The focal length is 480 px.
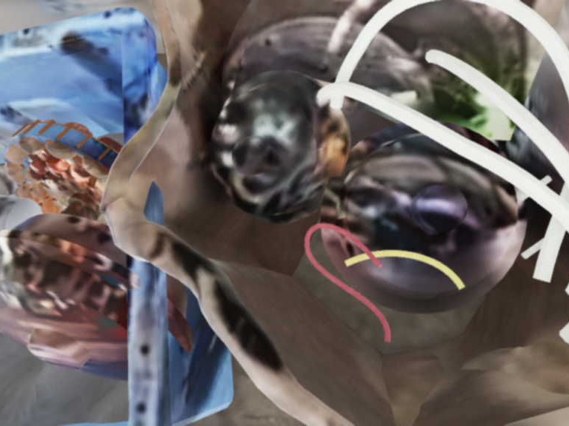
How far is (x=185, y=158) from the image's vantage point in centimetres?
34.7

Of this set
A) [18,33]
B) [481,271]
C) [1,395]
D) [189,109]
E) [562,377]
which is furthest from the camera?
[1,395]

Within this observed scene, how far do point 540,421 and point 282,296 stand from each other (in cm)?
18.6

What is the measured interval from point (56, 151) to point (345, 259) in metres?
0.21

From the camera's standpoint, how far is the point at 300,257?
452 millimetres

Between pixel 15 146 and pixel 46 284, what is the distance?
0.12m

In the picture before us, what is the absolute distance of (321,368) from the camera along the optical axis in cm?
22.3

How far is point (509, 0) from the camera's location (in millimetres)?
207

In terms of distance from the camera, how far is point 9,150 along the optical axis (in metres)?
0.35

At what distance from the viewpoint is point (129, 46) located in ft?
1.13

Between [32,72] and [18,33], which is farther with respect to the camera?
[32,72]

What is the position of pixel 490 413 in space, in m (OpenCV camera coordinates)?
(0.089, 0.086, 0.200)

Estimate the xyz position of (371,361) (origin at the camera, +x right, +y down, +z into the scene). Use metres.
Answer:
(0.062, 0.105, 0.334)

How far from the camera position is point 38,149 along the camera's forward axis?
0.34 meters

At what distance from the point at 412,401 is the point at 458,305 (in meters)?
0.06

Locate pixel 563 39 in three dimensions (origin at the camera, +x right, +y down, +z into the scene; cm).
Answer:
(15.1, -9.4, 25.1)

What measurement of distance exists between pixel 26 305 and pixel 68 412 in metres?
0.16

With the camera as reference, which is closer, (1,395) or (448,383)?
(448,383)

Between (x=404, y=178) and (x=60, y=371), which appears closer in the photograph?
(x=404, y=178)

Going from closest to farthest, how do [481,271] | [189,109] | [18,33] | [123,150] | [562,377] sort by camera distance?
[562,377]
[481,271]
[123,150]
[189,109]
[18,33]

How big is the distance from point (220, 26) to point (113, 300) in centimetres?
27.4

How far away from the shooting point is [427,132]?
0.20 meters

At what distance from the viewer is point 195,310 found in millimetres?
379
